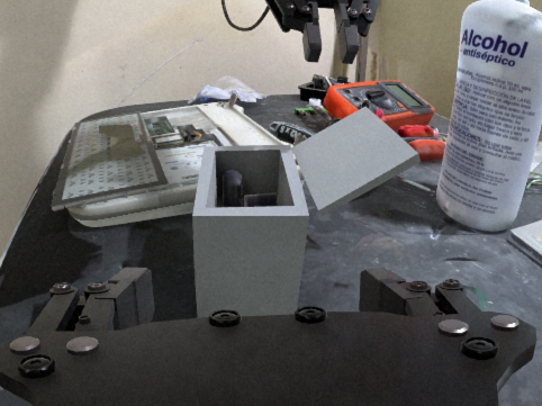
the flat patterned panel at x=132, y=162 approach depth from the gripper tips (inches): 8
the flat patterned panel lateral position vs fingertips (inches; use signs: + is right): -4
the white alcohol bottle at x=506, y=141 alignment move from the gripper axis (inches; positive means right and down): (8, -3)
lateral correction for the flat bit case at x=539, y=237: right
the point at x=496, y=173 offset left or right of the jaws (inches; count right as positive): 8
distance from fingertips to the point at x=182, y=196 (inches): 7
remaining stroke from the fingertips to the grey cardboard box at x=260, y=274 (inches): 2
